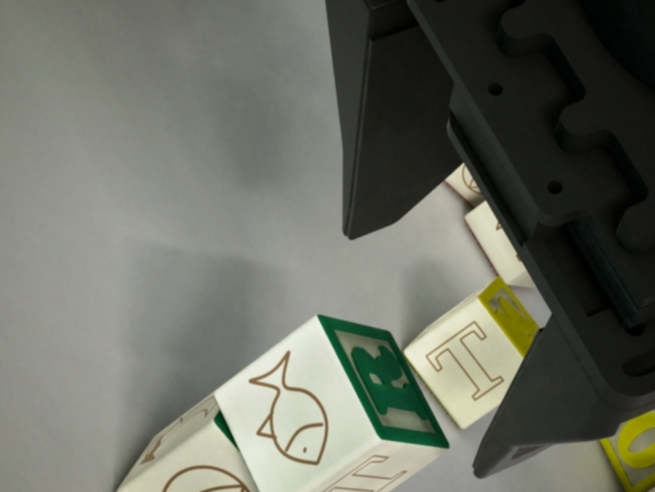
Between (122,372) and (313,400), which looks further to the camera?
(122,372)

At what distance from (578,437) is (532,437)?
0.022 metres

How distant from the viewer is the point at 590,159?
305 millimetres

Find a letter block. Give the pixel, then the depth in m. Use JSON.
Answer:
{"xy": [476, 359], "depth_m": 0.566}

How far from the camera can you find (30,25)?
51.1cm

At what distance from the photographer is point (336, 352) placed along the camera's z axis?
38.2 cm

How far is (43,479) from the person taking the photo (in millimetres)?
388

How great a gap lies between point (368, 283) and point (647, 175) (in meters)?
0.292

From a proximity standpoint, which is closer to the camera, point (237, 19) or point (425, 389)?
point (425, 389)

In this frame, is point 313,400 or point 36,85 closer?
point 313,400

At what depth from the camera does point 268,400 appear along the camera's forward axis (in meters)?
0.388

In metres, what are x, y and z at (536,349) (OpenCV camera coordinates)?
(0.035, 0.017, 0.323)

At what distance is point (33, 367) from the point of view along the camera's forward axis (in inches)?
16.15

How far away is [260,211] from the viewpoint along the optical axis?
556 millimetres

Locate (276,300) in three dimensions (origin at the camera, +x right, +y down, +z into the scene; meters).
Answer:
(-0.014, 0.015, 0.528)

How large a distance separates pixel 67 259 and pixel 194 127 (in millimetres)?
114

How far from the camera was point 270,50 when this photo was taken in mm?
645

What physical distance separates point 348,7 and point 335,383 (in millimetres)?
78
